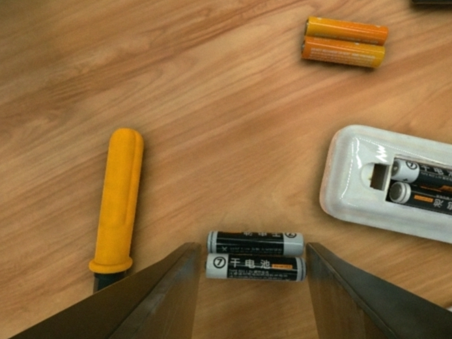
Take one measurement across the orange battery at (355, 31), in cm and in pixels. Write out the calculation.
True size: about 4.4 cm
Endpoints: (304, 27), (387, 35)
Size in the image = sqrt((387 - 304)^2 + (35 - 27)^2) = 83 px
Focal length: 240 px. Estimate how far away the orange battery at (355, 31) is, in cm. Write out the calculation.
Depth = focal length * true size / size in the image = 240 * 4.4 / 83 = 12.7 cm
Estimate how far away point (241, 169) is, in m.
0.135
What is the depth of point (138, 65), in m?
0.136
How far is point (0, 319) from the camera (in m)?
0.135
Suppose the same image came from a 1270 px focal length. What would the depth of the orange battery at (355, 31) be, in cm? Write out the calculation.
Depth = focal length * true size / size in the image = 1270 * 4.4 / 83 = 67.3 cm
